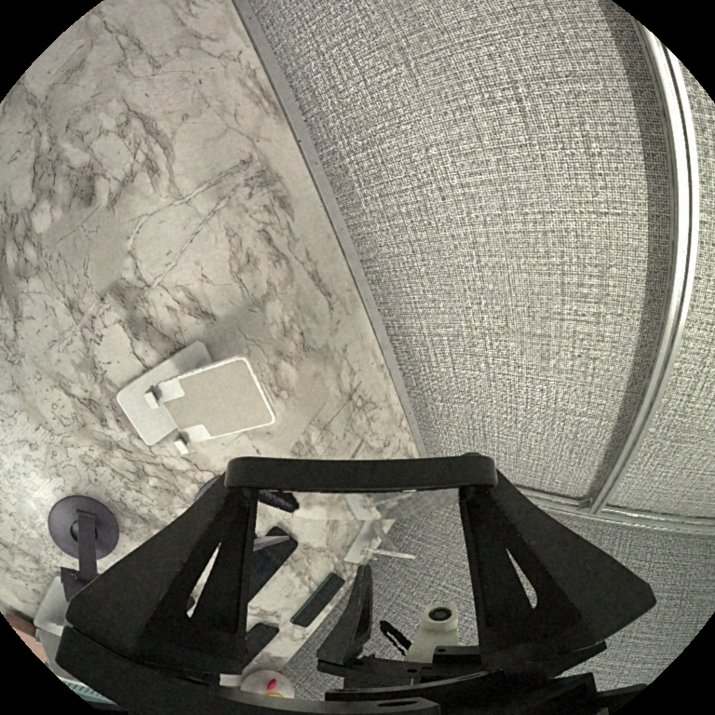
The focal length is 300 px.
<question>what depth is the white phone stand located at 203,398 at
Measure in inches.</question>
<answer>Roughly 9 inches from the viewpoint.</answer>
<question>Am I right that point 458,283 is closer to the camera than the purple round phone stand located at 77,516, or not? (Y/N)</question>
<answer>N.</answer>
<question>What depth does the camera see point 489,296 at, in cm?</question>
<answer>The depth is 41 centimeters.</answer>
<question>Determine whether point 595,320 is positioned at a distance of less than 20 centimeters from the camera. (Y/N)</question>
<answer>N.</answer>
